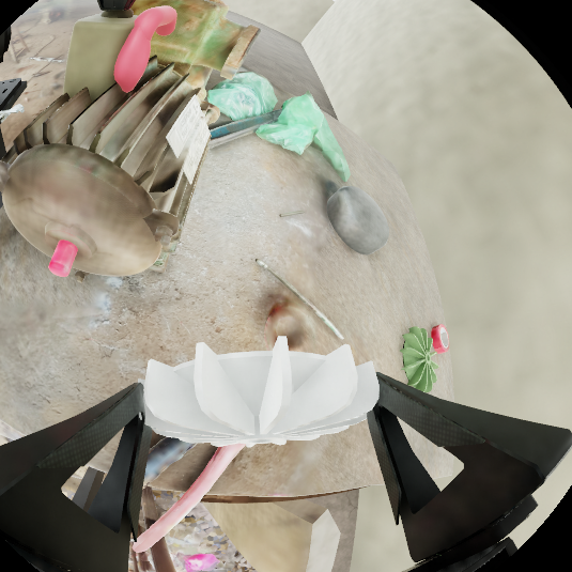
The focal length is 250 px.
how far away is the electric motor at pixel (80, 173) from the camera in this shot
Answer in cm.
6.7 cm
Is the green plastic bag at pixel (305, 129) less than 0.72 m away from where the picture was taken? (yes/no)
yes
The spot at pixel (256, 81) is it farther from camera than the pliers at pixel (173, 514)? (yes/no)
yes
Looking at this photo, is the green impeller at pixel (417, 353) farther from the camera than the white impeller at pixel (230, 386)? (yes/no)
yes
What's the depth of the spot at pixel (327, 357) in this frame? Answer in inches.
3.2 in
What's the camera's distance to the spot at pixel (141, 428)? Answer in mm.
72 mm
